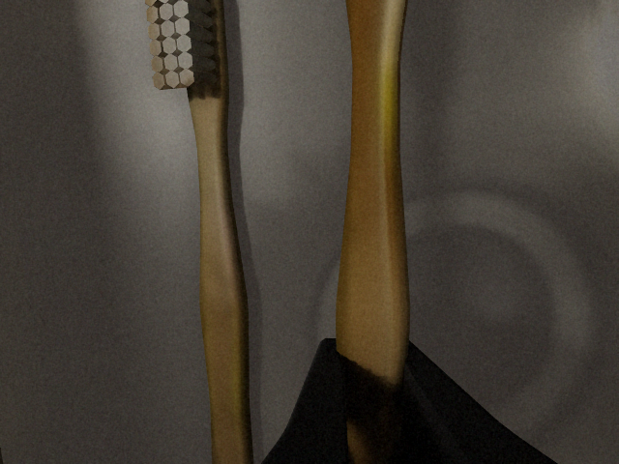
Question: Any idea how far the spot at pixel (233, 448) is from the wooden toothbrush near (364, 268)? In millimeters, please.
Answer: roughly 78mm

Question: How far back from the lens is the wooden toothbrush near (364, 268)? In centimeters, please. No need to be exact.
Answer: Looks like 7cm.

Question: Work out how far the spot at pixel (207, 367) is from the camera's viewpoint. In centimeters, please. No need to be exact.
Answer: About 12cm.

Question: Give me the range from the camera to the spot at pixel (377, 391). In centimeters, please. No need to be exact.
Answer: Maybe 8cm.

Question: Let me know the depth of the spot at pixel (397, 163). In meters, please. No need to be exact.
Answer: The spot at pixel (397, 163) sits about 0.07m away.

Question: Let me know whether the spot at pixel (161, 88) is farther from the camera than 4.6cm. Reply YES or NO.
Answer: YES

